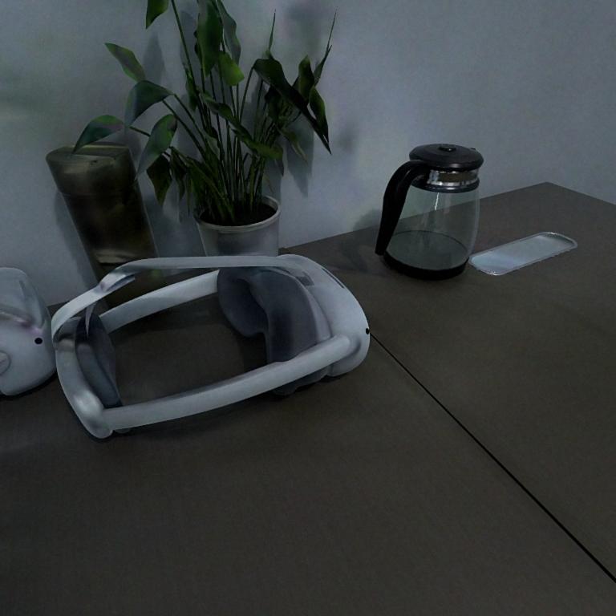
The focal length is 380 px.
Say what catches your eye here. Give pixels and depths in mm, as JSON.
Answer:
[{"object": "potted green plant", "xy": [258, 229], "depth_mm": 468}, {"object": "glass kettle", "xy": [444, 202], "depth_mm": 501}, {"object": "white vr headset", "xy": [275, 308], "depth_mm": 344}]

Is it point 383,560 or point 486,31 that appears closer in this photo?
point 383,560

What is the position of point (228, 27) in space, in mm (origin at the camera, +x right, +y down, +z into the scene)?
(-86, -306, 412)

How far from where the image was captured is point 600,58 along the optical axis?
0.77m

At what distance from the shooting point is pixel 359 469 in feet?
1.09

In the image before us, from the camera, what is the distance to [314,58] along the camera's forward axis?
51.1 cm

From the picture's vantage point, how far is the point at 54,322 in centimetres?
33.8

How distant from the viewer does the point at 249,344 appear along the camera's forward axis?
0.46m

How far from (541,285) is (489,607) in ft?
1.46

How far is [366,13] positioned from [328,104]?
4.70 inches

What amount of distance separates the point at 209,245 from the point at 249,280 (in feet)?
0.42

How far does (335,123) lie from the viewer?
22.70 inches

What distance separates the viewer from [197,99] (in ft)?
1.27

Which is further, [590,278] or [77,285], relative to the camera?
[590,278]

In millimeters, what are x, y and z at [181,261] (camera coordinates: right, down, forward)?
(-119, -44, 357)

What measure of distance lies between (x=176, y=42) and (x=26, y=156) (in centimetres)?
21.4

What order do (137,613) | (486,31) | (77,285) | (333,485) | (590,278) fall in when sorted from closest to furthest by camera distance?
(137,613) < (333,485) < (77,285) < (590,278) < (486,31)

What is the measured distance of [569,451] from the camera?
1.136 ft
